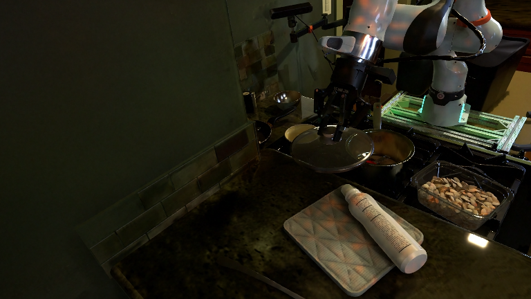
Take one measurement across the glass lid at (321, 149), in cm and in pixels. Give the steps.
Real size ~ 19.1 cm
Edge pixels: (289, 152), (373, 145)
Size in pixels = sqrt((373 - 289)**2 + (152 - 145)**2) = 84 px
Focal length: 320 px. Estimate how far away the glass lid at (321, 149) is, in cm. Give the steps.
Depth = focal length * real size / size in pixels = 320 * 19.1 / 84 = 72.8 cm
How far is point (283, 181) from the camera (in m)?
0.771
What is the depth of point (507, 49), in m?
1.352
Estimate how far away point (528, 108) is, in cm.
138.2
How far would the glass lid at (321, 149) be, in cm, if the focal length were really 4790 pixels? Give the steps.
Depth = focal length * real size / size in pixels = 4790 * 19.1 / 84 = 1089.2 cm
